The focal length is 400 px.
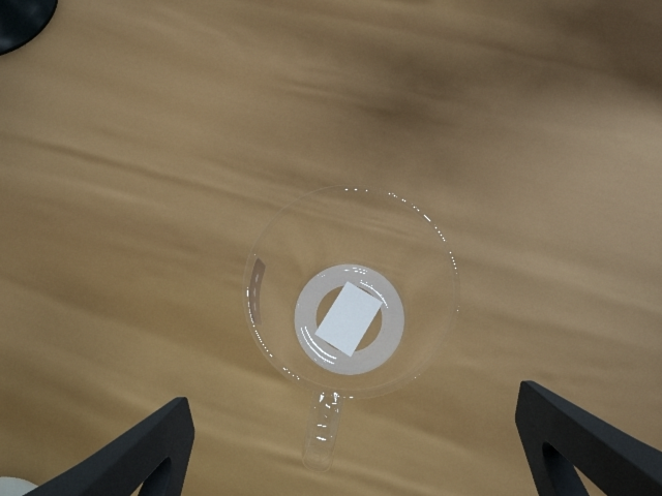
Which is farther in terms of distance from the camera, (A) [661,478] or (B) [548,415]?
(B) [548,415]

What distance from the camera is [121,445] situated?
8.3 cm

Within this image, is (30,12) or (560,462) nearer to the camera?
(560,462)

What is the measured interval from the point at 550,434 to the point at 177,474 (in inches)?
3.55

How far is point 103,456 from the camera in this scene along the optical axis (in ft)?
0.261

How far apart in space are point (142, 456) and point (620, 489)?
91 mm

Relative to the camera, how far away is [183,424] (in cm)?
10.7

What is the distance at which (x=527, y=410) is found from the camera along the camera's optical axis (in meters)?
0.103

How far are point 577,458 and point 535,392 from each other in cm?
1.8

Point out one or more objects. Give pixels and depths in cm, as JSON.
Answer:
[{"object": "clear glass mug", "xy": [394, 310], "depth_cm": 22.8}]

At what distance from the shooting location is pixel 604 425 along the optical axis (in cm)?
7.9

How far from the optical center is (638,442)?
0.072 meters

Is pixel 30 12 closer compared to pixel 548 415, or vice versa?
pixel 548 415

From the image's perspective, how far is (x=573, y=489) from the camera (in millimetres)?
90

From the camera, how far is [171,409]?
10.0 centimetres

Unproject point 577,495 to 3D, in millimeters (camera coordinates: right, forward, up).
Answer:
(54, 89, -54)

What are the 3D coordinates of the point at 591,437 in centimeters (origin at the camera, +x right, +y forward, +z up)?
(4.9, 7.6, -3.6)
